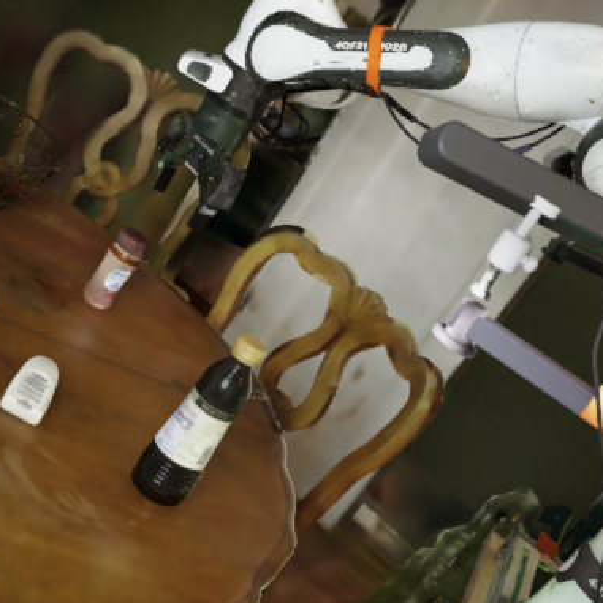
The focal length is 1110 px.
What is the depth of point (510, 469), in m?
2.932
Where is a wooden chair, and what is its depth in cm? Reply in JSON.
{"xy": [366, 325], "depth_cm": 169.5}
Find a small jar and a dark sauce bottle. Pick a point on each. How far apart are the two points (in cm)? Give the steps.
Small jar: at (95, 292), depth ≈ 154.5 cm
Dark sauce bottle: at (201, 413), depth ≈ 116.6 cm
Difference in the image plane ≈ 20.3 cm
Depth difference = 154.5 − 116.6 = 37.9 cm
Total distance = √(difference in the image plane² + depth difference²) = √(20.3² + 37.9²) = 43.0 cm
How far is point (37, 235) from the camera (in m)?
1.667
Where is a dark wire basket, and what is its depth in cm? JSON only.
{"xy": [53, 170], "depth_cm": 159.1}
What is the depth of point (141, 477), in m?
1.204
